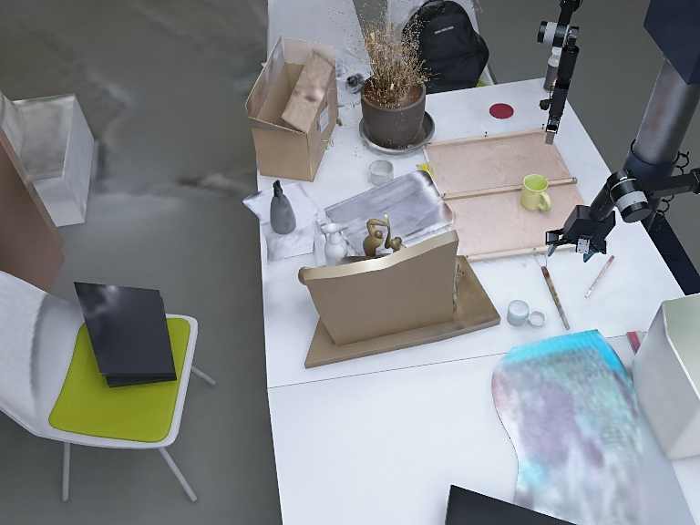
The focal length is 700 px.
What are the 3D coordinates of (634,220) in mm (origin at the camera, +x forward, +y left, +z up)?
(1484, -608, 90)

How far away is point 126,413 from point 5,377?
37.4cm

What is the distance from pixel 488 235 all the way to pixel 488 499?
2.953 ft

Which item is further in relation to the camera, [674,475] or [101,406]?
[101,406]

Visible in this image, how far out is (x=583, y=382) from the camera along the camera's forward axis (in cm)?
186.3

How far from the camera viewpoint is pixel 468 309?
201.6cm

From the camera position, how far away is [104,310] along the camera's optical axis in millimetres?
2298

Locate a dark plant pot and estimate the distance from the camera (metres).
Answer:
[393,120], 2.375 metres

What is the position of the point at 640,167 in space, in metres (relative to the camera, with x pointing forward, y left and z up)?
(2.298, -0.960, 0.315)

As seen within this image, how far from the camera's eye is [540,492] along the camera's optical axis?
5.515 ft

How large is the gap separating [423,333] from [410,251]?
13.52 inches

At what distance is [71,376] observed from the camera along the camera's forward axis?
2298mm

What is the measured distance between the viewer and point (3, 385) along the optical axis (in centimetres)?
209.2

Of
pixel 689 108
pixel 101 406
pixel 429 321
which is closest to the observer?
pixel 429 321

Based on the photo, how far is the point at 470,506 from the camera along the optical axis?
62.35 inches

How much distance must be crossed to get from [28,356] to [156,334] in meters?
0.401

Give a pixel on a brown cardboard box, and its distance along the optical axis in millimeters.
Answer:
[310,74], 2396 millimeters

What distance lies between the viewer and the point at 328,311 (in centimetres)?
183.1

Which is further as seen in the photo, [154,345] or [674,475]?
[154,345]

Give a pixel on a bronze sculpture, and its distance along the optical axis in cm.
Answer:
(410, 287), 182.5 cm
